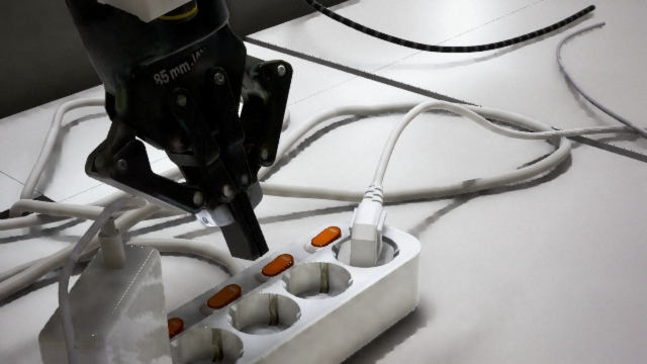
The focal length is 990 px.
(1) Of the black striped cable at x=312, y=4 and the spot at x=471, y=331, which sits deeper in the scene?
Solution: the black striped cable at x=312, y=4
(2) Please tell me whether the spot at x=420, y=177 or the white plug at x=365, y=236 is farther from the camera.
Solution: the spot at x=420, y=177
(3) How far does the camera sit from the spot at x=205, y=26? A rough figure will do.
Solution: 48 centimeters
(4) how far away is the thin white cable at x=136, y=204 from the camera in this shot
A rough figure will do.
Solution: 40 centimeters
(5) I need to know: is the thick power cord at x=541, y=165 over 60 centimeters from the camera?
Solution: yep
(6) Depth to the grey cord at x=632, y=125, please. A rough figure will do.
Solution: 79 centimeters
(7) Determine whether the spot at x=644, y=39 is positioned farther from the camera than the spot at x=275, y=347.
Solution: yep
